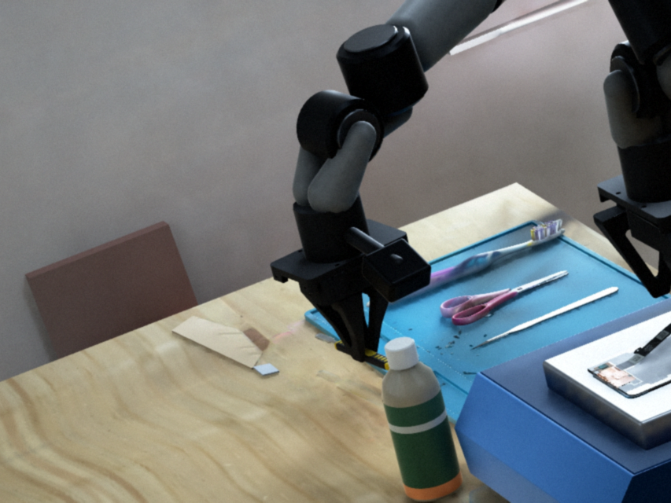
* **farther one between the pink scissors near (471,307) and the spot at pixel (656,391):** the pink scissors near (471,307)
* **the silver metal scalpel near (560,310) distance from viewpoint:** 2.80 m
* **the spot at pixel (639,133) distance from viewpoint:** 2.32 m
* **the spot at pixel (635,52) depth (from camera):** 2.25 m
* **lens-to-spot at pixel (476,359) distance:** 2.76 m
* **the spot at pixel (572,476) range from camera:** 2.37 m
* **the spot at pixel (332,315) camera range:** 2.72 m
